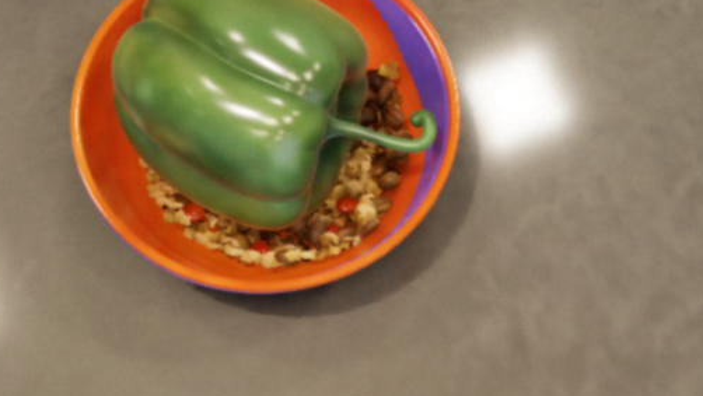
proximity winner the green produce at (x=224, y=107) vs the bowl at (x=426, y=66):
The green produce
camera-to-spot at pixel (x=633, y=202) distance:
428 mm
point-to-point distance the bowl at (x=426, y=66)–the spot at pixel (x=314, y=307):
101 mm
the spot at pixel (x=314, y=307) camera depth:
409 mm
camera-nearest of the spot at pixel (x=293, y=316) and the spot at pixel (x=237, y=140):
The spot at pixel (x=237, y=140)
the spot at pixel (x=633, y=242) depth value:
421 mm
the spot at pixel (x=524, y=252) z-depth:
419 mm
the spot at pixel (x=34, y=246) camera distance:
416 mm
